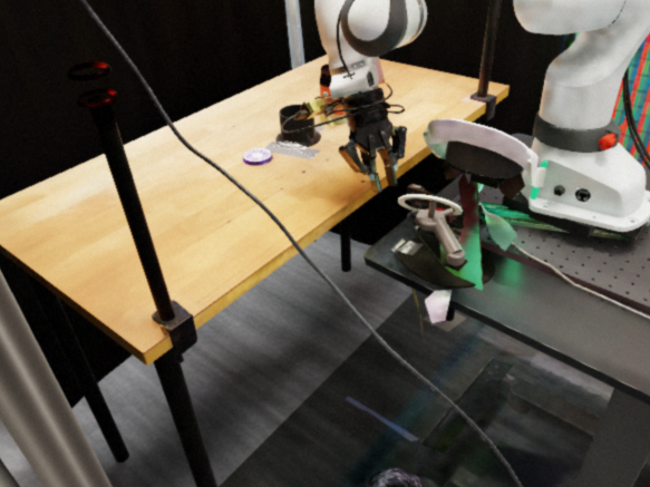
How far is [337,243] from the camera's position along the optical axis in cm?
240.0

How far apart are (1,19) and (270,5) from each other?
2.838 ft

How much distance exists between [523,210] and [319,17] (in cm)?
47.9

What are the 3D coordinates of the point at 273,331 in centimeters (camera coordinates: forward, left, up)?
(199.0, 18.6, -31.9)

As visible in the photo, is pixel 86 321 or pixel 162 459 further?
pixel 86 321

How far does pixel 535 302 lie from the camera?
839mm

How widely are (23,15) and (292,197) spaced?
2.598ft

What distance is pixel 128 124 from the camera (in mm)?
1574

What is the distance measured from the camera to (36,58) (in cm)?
133.3

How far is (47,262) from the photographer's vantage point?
954 mm

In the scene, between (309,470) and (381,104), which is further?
(309,470)

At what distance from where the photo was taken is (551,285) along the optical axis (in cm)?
86.8

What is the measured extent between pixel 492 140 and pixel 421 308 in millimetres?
1327

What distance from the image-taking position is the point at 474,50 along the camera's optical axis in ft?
5.385

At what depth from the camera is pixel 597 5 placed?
0.753 metres

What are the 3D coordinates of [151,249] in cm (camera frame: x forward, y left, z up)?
(73.4, 23.2, -0.8)
